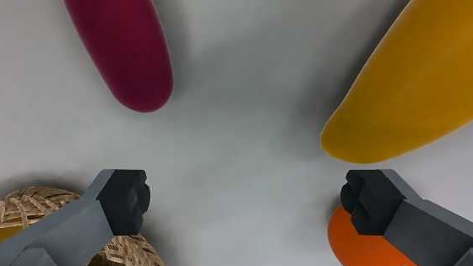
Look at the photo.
> Along the tool's pointing axis, how far past the tip is the spot at pixel (371, 19) in cm?
8.5 cm
> Along the tool's pointing axis, how far past the tip is the dark red vegetable near (144, 84) in cm?
5.5 cm
> Along the tool's pointing axis, how far past the tip is the spot at pixel (198, 70) in cm?
8.8 cm
> Along the tool's pointing axis, how far past the tip is the spot at pixel (229, 75) in cm?
8.7 cm
> The dark red vegetable near (144, 84) sits on which side of the fingers, left or right?
Left
> Which way is the spot at pixel (198, 70) from the gripper, left or right?
Left
